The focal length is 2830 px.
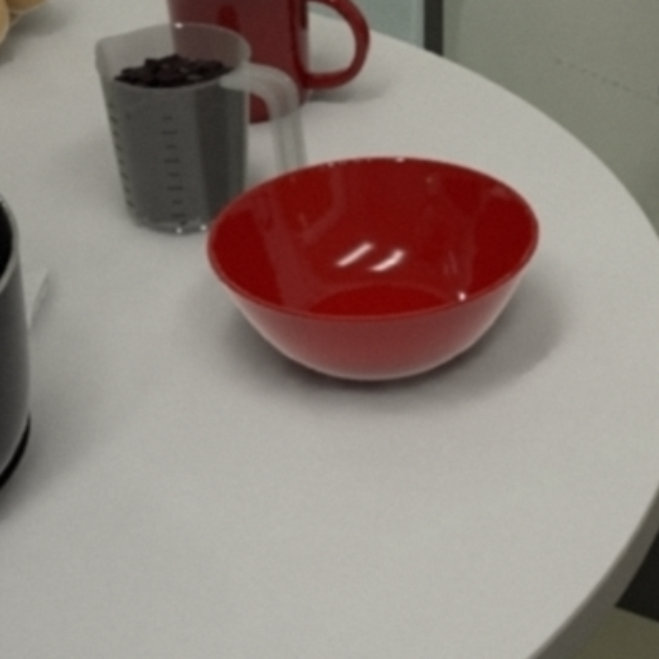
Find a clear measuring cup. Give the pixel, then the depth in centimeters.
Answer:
(189,153), 146.2 centimeters

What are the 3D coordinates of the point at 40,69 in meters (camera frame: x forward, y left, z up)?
(1.676, 0.171, 0.154)

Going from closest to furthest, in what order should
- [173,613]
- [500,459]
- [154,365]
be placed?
1. [173,613]
2. [500,459]
3. [154,365]

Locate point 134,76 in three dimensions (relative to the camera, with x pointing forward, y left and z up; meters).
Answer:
(1.485, 0.102, 0.133)

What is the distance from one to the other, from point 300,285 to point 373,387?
8.8cm

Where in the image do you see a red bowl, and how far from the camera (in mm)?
(452, 256), 1418 mm

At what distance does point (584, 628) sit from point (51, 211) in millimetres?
452

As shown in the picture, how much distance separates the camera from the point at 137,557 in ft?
4.083

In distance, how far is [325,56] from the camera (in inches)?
65.68

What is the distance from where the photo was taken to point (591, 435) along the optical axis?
1305 mm

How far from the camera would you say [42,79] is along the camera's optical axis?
1664mm

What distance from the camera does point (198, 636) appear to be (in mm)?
1193

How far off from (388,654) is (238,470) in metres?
0.157

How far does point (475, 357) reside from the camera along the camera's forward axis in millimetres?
1370

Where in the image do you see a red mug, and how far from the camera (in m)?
(263, 9), 1.558 m

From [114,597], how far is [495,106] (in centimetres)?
48.7

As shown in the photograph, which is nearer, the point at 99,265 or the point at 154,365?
the point at 154,365

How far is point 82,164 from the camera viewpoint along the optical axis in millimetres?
1568

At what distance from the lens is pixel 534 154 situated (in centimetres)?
154.6

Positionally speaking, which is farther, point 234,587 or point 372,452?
point 372,452
